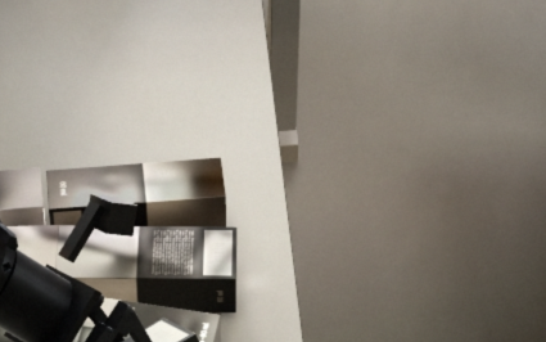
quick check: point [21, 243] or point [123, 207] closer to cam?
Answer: The closer one is point [123, 207].
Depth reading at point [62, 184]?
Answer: 2.01 meters.
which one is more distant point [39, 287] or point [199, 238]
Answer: The more distant is point [199, 238].
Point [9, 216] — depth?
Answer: Its depth is about 2.00 meters.
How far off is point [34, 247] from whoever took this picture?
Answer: Maybe 1.98 meters.
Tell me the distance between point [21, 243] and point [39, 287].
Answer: ~0.38 meters
